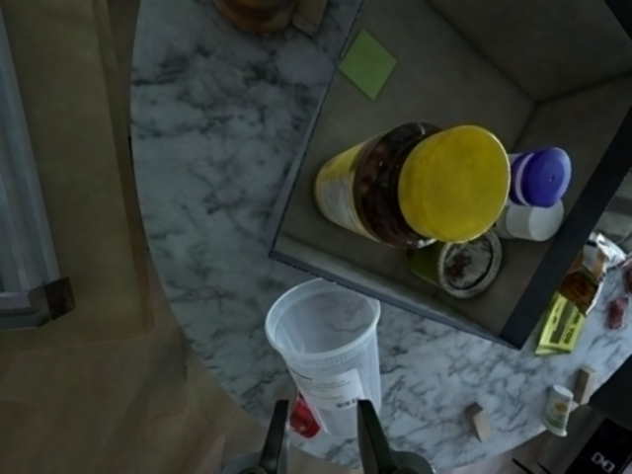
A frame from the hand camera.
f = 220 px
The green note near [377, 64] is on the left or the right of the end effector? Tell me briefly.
Right!

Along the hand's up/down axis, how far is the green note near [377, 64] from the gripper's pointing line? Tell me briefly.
Around 291 mm up, I think.

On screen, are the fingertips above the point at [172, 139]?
No.

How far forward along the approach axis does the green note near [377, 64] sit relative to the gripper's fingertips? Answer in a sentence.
That'd be 101 mm.

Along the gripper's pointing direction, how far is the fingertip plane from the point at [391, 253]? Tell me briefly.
About 176 mm.

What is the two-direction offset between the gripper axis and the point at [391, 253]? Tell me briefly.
97 mm to the right and 87 mm up, roughly.

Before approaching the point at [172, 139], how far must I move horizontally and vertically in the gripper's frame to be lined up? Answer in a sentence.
Aligning the claw with the point at [172, 139] in the gripper's frame takes 144 mm to the left and 195 mm up.

